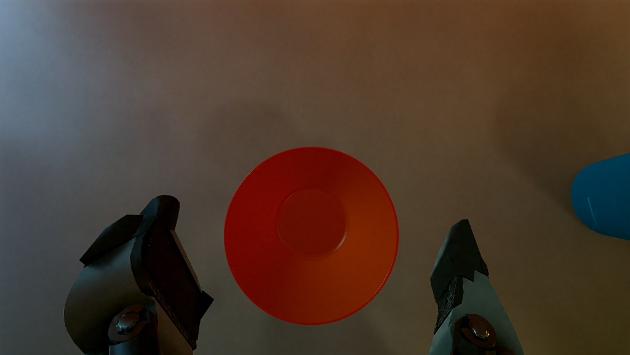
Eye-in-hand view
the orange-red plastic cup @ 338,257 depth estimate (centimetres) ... 19
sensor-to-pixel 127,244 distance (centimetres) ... 8
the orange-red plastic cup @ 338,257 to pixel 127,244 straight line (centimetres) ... 13
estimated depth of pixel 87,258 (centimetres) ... 7
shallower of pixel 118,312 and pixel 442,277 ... pixel 118,312
